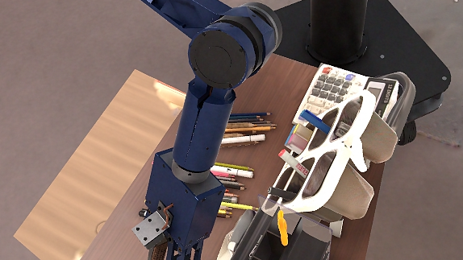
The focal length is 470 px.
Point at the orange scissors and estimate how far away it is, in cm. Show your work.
Pixel: (280, 214)
Opposite edges: (280, 210), (284, 245)
Apparent size = √((284 - 280)² + (245 - 210)²) = 35 px
Actual size ≈ 5.1 cm
Distance = focal length × actual size / apparent size = 470 × 5.1 / 35 = 68.5 cm
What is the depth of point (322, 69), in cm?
98.9
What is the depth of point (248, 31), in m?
0.44
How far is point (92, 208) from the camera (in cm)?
116.7
